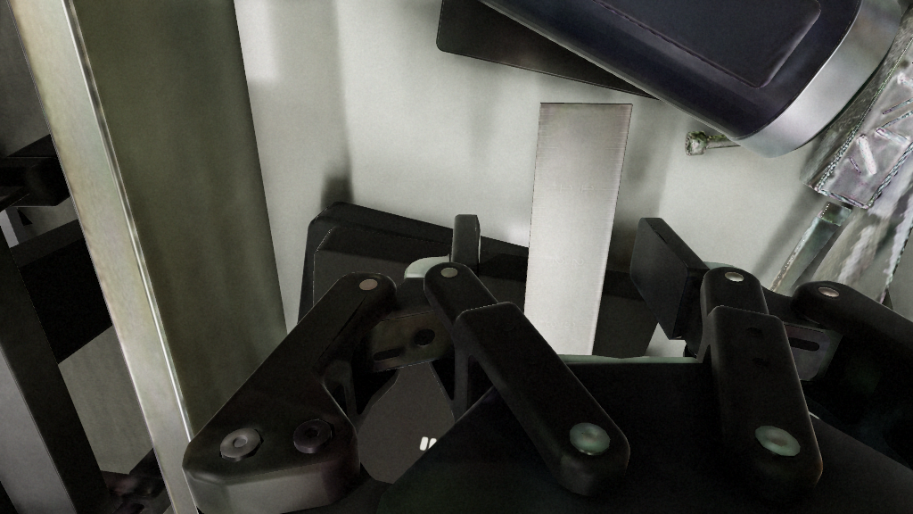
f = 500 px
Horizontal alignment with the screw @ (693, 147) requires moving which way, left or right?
right
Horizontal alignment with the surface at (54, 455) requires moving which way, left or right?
left
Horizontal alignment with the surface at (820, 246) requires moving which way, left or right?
right
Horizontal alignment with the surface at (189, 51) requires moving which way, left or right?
left
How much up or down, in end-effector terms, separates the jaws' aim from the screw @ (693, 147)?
up: 1.0 in
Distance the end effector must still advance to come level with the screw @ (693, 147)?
0.9 in
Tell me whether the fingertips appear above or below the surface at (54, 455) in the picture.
above
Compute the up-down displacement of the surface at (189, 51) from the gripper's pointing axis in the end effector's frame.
up: 2.2 in
